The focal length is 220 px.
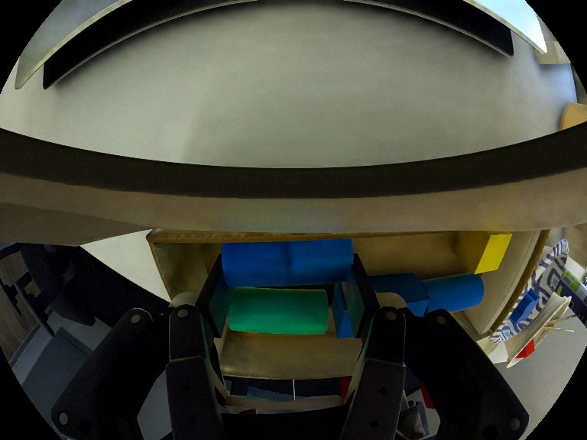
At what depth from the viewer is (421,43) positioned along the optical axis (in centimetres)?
8.0

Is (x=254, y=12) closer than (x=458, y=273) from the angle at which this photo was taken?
Yes

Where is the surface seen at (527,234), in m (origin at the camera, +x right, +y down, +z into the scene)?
(0.174, 0.011, 0.097)

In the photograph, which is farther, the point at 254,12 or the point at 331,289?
the point at 331,289

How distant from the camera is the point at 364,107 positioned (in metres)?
0.10

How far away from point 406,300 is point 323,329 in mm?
53

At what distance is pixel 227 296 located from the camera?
96 millimetres

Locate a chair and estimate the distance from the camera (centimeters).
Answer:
[60,296], 52.3 centimeters

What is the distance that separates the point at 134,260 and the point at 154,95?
0.397 ft

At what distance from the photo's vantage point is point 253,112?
0.10 m

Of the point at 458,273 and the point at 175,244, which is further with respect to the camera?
the point at 458,273

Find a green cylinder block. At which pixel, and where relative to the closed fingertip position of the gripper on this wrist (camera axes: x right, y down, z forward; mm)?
[305, 314], offset (9, 30, 4)

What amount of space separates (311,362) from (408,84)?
0.19 metres

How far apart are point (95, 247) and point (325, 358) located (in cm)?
21.2

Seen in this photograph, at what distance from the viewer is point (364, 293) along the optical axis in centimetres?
7.9

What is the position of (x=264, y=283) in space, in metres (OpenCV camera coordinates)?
(-0.013, 0.029, 0.097)

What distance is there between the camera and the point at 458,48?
0.08m

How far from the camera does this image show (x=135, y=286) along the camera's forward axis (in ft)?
3.77

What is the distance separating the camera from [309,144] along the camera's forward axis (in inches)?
4.22
